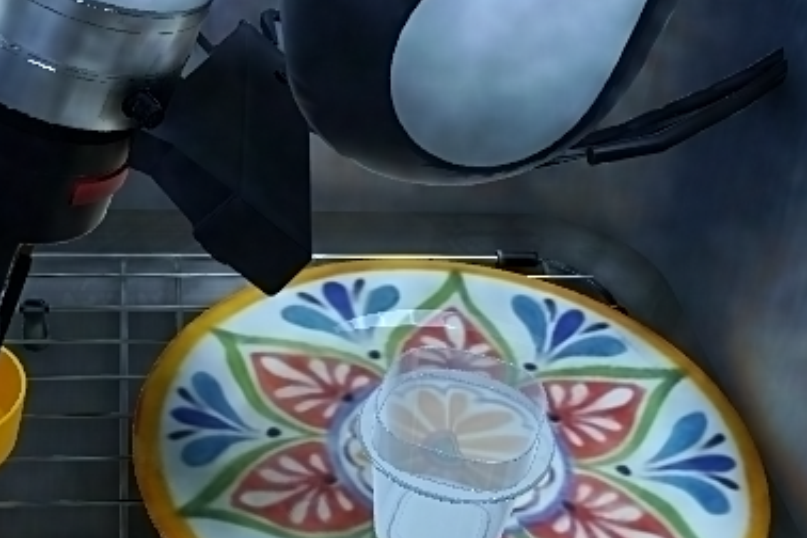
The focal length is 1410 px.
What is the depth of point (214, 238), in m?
0.459
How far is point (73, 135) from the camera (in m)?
0.469
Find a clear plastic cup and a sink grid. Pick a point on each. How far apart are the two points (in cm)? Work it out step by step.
Clear plastic cup: at (417, 432), depth ~ 57.5 cm
Sink grid: at (35, 321), depth ~ 67.8 cm
Difference in the image plane ~ 18.1 cm
Depth difference = 67.8 - 57.5 = 10.3 cm
Total distance = sqrt(difference in the image plane**2 + depth difference**2) = sqrt(18.1**2 + 10.3**2) = 20.8 cm
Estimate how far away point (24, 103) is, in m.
0.444
